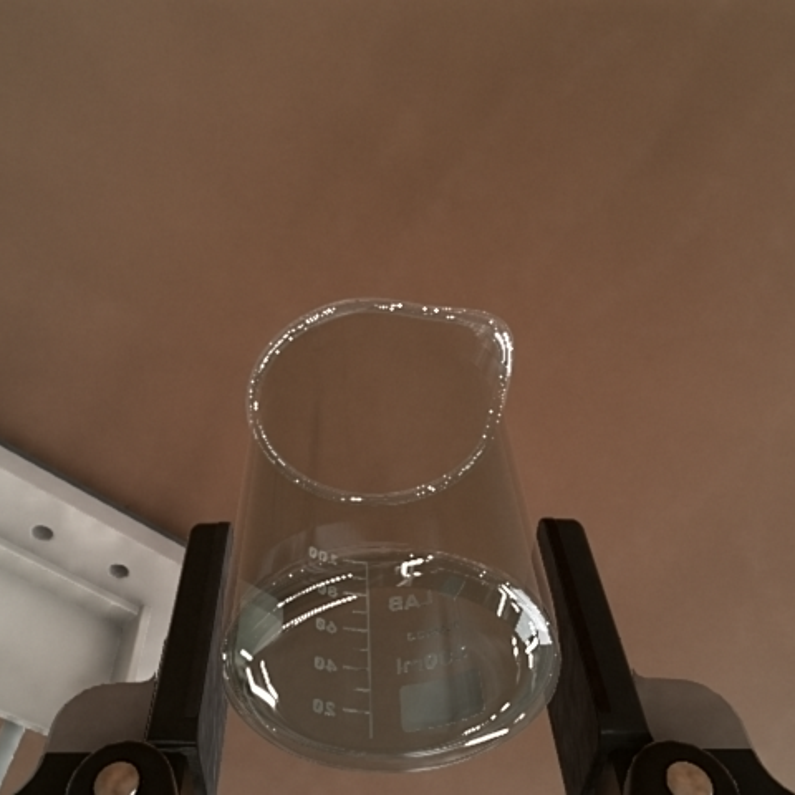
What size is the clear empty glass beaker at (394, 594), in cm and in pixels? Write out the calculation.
Actual size ≈ 8.1 cm
Edge pixels: (380, 773), (418, 303)
Size in pixels = sqrt((418 - 380)^2 + (773 - 303)^2) = 472 px
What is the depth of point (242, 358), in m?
0.220
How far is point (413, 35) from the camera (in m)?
0.172
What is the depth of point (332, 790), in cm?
35.7
